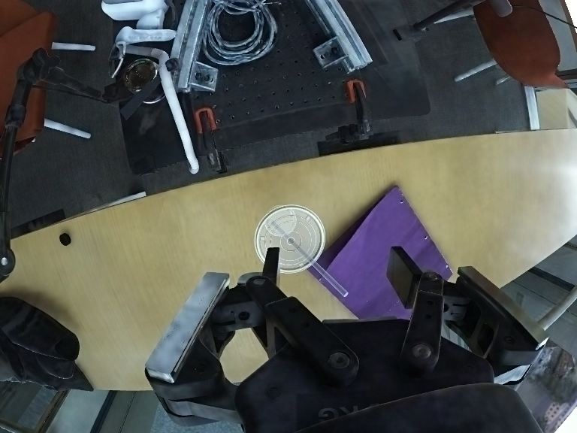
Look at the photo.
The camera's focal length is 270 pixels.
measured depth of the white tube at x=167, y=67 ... 12.9 inches
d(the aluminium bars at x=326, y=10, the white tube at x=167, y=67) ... 11.0 inches
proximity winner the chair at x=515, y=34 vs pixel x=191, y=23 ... Pixel x=191, y=23
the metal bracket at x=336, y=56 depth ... 16.2 inches
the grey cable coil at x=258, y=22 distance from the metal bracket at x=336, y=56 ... 5.8 inches
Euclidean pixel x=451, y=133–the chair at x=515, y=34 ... 27.6 inches
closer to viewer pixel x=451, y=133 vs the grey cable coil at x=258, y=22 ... The grey cable coil at x=258, y=22
